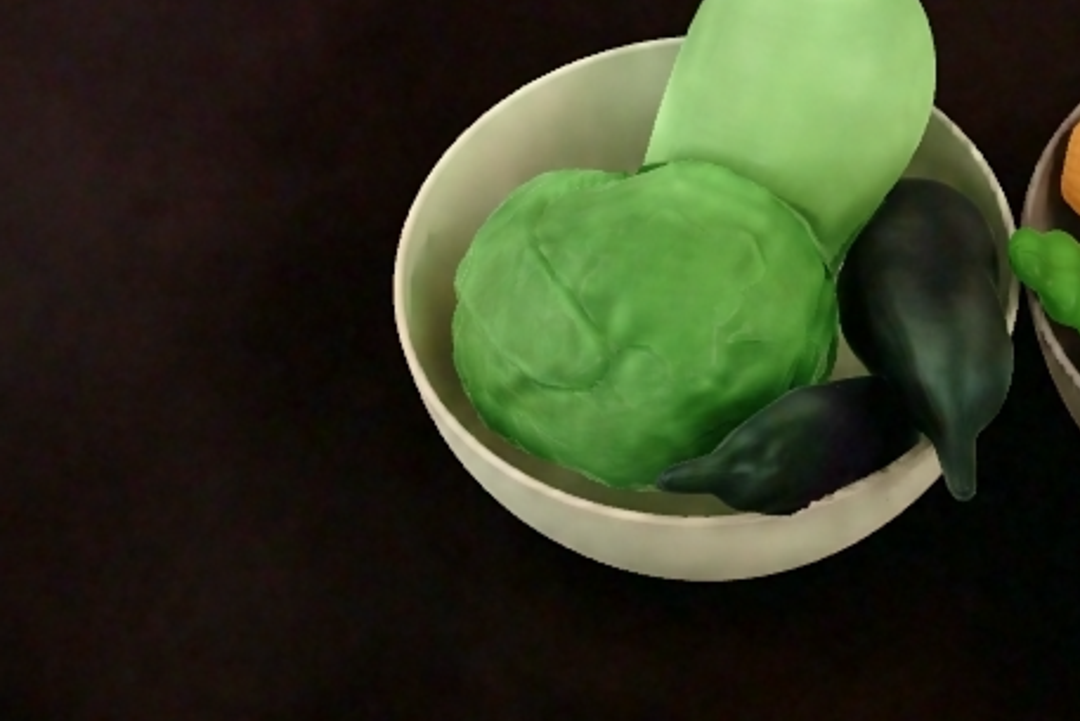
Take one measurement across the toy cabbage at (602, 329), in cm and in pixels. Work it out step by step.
Actual span ≈ 9.7 cm
Edge pixels: (478, 415), (782, 205)
Span in pixels = sqrt((782 - 478)^2 + (415 - 205)^2) = 369 px
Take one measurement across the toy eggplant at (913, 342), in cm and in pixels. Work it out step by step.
Actual span ≈ 4.0 cm
Edge pixels: (853, 352), (1006, 327)
Span in pixels = sqrt((1006 - 853)^2 + (352 - 327)^2) = 155 px
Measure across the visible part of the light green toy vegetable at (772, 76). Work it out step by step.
Actual span ≈ 6.9 cm
Edge pixels: (687, 32), (914, 151)
Span in pixels = sqrt((914 - 687)^2 + (151 - 32)^2) = 256 px
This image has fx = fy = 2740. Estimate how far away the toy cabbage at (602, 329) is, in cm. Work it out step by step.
Distance from the camera = focal length * actual span / span in pixels = 2740 * 9.7 / 369 = 72.0 cm
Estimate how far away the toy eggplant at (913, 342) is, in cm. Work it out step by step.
Distance from the camera = focal length * actual span / span in pixels = 2740 * 4.0 / 155 = 70.7 cm
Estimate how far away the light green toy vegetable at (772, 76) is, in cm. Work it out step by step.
Distance from the camera = focal length * actual span / span in pixels = 2740 * 6.9 / 256 = 73.9 cm
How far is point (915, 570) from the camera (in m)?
0.754
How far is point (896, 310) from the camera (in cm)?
70.1
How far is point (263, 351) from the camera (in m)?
0.821
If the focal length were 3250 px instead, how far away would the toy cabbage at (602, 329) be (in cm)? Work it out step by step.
Distance from the camera = focal length * actual span / span in pixels = 3250 * 9.7 / 369 = 85.4 cm
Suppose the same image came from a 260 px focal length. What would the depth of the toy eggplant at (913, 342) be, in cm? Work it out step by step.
Distance from the camera = focal length * actual span / span in pixels = 260 * 4.0 / 155 = 6.7 cm
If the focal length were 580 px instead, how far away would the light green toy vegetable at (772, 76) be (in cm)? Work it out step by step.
Distance from the camera = focal length * actual span / span in pixels = 580 * 6.9 / 256 = 15.6 cm
